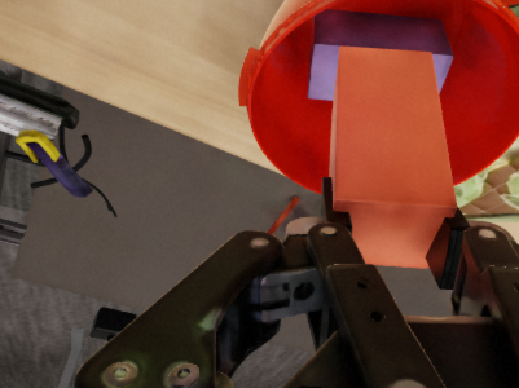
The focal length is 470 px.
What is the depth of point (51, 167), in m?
0.506
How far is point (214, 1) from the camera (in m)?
0.273
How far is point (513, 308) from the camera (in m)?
0.090
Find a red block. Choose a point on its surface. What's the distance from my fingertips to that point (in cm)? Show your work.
Where the fingertips would meet: pixel (377, 203), depth ≈ 17.1 cm
Red block: pixel (381, 127), depth ≈ 15.7 cm
Ahead = object depth - fingertip depth = 15.7 - 17.1 = -1.4 cm
Right of the fingertips ≈ -0.1 cm
Down from the fingertips ≈ -2.6 cm
Straight-line distance = √(ahead² + right² + down²) = √((-1.4)² + (-0.1)² + (-2.6)²) = 3.0 cm
